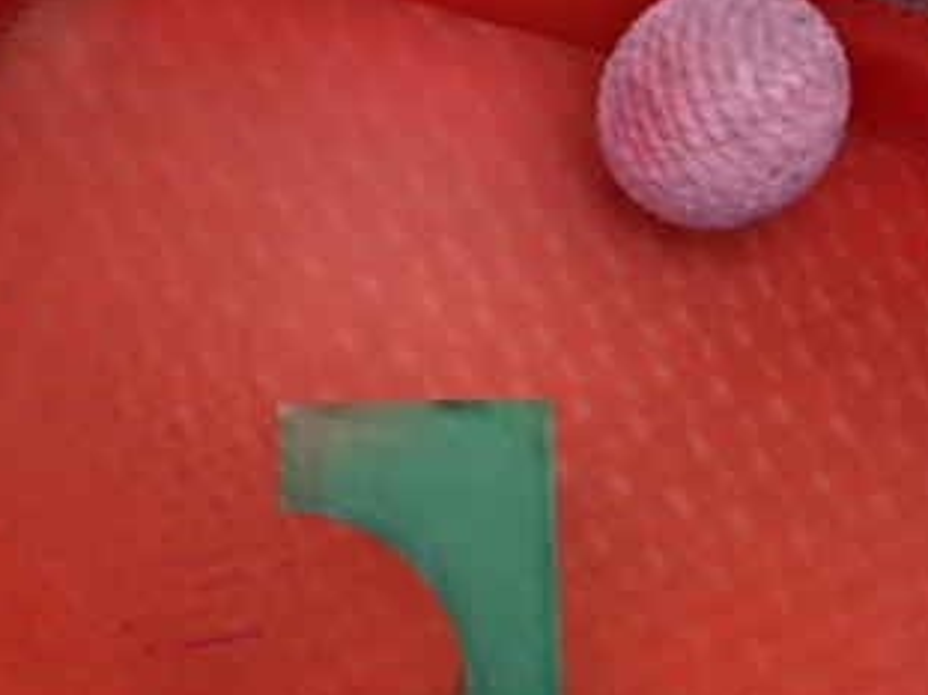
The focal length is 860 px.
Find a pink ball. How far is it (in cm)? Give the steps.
Pixel: (735, 82)
Edge pixels: (596, 102), (850, 102)
Span in the image = 850 - 596 = 254 px
Actual span ≈ 3.9 cm
Distance from the camera = focal length · actual span / span in the image = 860 · 3.9 / 254 = 13.2 cm
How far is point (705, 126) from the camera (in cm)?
13.0
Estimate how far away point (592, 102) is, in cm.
16.5
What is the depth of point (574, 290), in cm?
16.3
